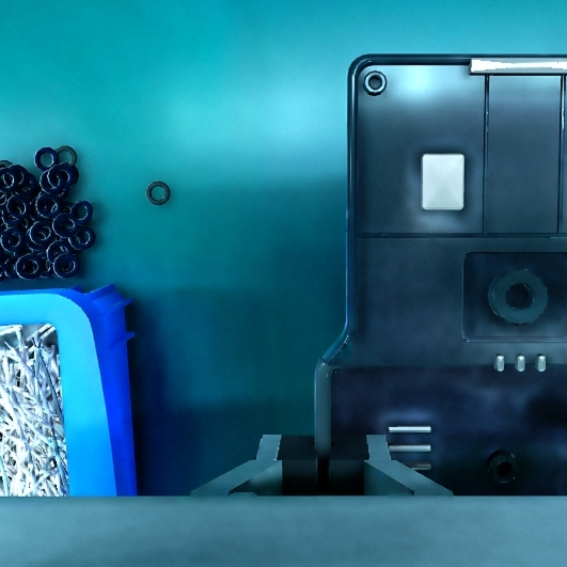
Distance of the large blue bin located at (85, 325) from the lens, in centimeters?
21.3
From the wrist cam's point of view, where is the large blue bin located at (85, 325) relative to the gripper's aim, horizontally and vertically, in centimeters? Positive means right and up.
-8.6, 2.3
